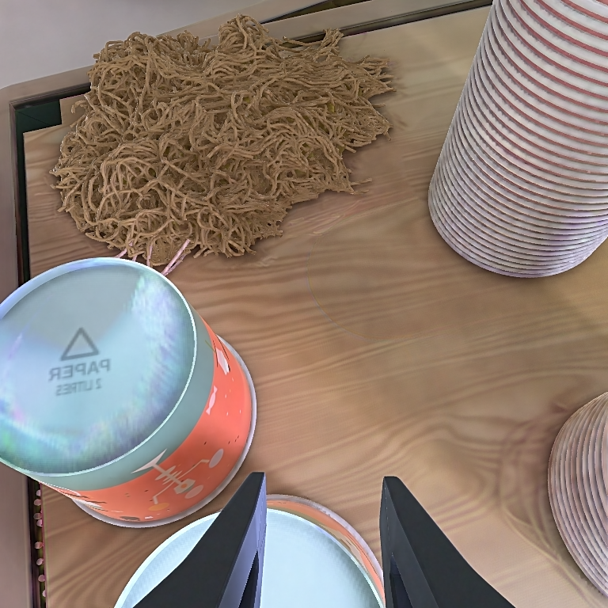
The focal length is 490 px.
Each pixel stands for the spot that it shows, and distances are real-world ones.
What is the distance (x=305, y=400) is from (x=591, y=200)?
25.6cm

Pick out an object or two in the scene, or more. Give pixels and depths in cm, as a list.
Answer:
- orange paper cup [123, 397]: 26.7 cm

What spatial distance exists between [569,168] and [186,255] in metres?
0.32

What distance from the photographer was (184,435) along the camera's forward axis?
276 mm

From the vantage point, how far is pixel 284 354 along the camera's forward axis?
1.354 feet

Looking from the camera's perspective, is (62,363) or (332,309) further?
(332,309)

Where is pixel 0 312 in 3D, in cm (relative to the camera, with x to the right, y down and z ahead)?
(-18.0, 0.5, 28.8)

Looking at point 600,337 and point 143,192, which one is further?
point 143,192

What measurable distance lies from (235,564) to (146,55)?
0.54 meters

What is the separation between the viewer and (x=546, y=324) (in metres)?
0.42

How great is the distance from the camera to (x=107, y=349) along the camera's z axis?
0.28 metres

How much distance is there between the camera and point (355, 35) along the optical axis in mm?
597

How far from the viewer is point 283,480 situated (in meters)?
0.37

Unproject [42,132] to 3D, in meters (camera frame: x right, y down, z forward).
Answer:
(-0.289, -0.189, 0.537)

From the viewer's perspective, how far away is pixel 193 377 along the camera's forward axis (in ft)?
0.87

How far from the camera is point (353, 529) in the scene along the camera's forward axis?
348 millimetres
